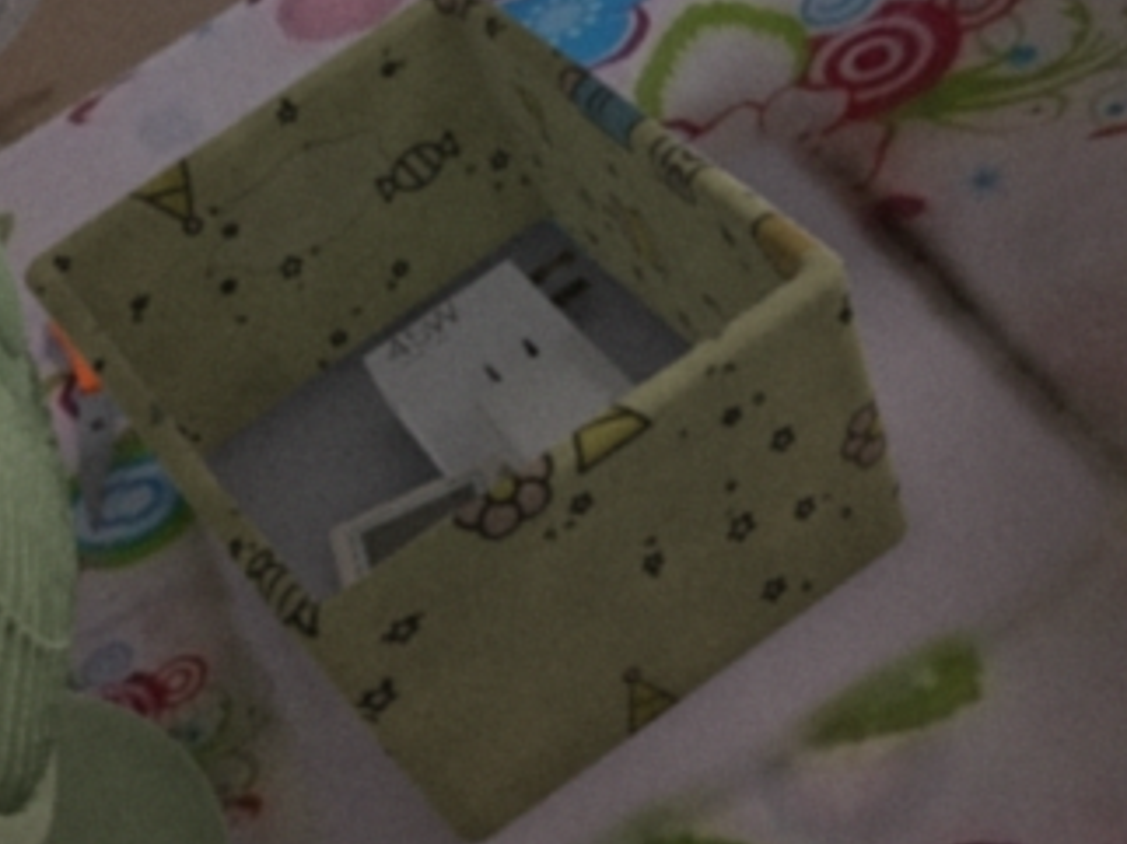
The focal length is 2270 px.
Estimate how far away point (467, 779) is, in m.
0.57
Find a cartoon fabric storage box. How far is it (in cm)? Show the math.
Location: (540, 572)
Endpoints: (240, 570), (748, 189)
Size in the image = sqrt((748 - 240)^2 + (570 - 189)^2) = 635 px
Real size ≈ 15.8 cm
Depth = focal length * real size / size in the image = 2270 * 15.8 / 635 = 56.5 cm
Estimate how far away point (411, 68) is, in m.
0.69
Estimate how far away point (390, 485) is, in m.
0.68
